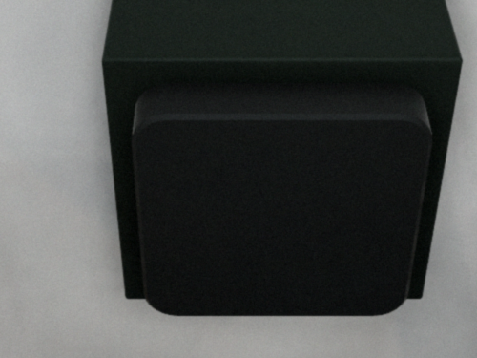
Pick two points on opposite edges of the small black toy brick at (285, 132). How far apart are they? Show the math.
Physical span ≈ 3.2 cm
Edge pixels: (108, 132), (450, 132)
Apparent span = 450 - 108 = 342 px
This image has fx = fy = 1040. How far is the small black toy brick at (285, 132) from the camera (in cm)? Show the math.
Distance = focal length × physical span / apparent span = 1040 × 3.2 / 342 = 9.7 cm
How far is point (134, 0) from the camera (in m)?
0.098
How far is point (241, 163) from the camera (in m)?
0.092
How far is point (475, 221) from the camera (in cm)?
13.1
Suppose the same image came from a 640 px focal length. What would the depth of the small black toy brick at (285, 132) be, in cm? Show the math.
Distance = focal length × physical span / apparent span = 640 × 3.2 / 342 = 6.0 cm
